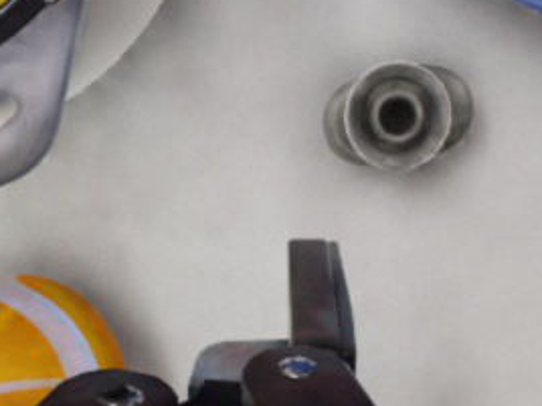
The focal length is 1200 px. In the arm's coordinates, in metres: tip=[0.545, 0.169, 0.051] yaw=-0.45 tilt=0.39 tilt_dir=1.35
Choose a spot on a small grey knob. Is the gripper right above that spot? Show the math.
Small grey knob: pixel (385, 108)
Where the gripper would land: (455, 265)
Error right in the picture ≈ -0.015 m
Error up in the picture ≈ 0.032 m
Picture right, in the arm's axes = (cos(yaw), sin(yaw)) = (cos(-0.45), sin(-0.45)) = (0.900, -0.435)
Picture up, in the arm's axes = (-sin(yaw), cos(yaw)) = (0.435, 0.900)
Move = error right × picture right + error up × picture up = -0.015 × (0.900, -0.435) + 0.032 × (0.435, 0.900) = (0.000, 0.035) m
New position = tip + move = (0.545, 0.169) + (0.000, 0.035) = (0.545, 0.204) m
Distance to move = √(0.000² + 0.035²) = 0.035 m
Lined up (within 0.02 m)? 0.035 ≥ 0.02, so no
